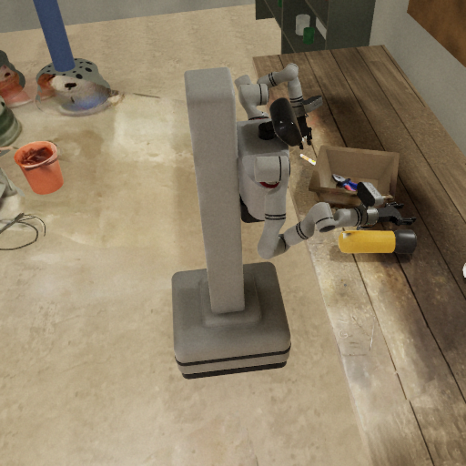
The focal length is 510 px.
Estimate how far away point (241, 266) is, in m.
2.156
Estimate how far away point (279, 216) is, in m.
1.628
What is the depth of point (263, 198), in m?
1.810
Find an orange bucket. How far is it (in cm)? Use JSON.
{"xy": [43, 165], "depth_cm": 339.9}
